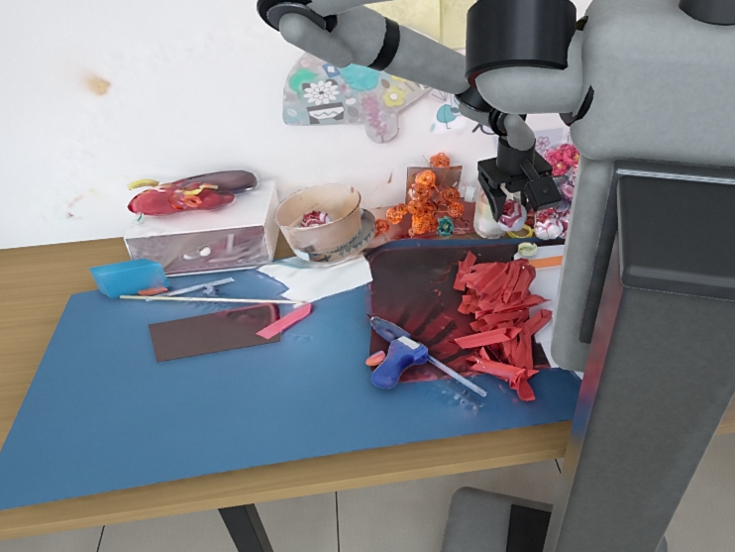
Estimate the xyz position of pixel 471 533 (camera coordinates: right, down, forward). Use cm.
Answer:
(22.6, 55.6, 132.0)

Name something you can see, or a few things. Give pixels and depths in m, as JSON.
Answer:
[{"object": "beige round bowl", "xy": [329, 241], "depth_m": 1.078}, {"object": "blue glue gun", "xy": [402, 355], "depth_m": 0.888}, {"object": "white box", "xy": [223, 243], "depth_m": 1.101}]

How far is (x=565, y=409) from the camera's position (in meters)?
0.827

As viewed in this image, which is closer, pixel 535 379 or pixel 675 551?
pixel 535 379

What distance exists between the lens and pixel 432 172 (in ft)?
3.828

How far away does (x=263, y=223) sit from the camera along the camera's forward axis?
107.7 cm

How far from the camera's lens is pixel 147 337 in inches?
40.36

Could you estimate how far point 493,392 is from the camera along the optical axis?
2.809ft

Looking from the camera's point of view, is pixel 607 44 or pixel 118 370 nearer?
pixel 607 44

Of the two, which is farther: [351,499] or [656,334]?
[351,499]

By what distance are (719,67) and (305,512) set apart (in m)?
1.458

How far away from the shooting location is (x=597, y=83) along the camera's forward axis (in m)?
0.473

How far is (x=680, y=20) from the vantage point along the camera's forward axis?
43.6 centimetres

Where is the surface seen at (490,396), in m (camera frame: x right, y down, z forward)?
(0.176, 0.171, 0.853)

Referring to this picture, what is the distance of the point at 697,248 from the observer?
0.416 meters

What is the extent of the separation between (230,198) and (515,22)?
0.773m

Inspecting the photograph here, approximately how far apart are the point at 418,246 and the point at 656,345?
0.677m

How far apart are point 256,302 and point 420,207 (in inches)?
13.81
